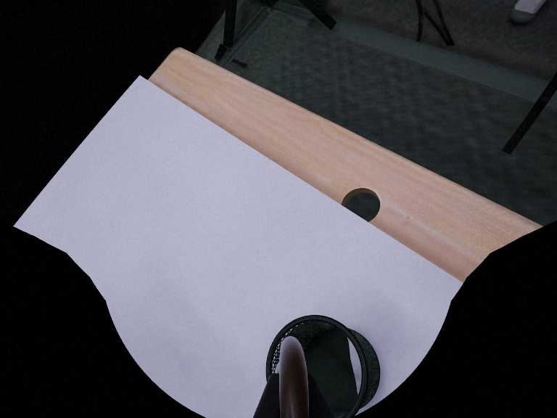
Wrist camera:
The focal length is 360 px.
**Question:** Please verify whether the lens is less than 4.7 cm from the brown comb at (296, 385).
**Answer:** No

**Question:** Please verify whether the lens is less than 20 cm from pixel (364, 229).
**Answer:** No

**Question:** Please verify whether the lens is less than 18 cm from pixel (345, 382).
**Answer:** No

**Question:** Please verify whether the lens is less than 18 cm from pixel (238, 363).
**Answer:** No

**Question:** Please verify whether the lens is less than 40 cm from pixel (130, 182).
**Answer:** No

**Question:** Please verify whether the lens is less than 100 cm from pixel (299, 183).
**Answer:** Yes

